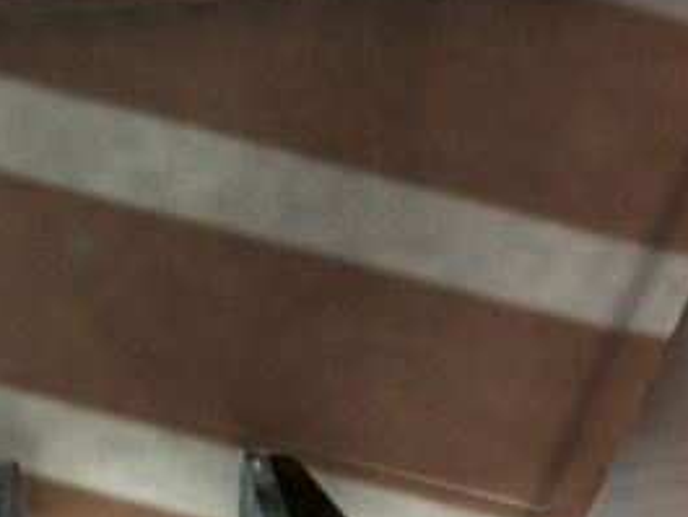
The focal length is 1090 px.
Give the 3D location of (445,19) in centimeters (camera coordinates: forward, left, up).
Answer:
(8.8, -0.8, 1.9)

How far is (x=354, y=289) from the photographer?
9.5 cm

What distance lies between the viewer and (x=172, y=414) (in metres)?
0.096

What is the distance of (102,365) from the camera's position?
9.3 cm

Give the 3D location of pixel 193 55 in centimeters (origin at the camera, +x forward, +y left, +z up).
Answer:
(8.5, 1.2, 1.6)

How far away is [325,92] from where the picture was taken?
8.8 cm

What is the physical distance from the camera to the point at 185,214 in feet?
0.293

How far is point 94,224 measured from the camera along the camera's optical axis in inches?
3.47

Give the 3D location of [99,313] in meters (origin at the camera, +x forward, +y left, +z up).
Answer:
(0.091, 0.021, -0.005)

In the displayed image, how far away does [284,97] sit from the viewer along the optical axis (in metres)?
0.087

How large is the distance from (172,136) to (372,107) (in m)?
0.016

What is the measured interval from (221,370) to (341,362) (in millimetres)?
10

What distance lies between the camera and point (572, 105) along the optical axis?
9.2 cm

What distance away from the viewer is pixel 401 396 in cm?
9.9
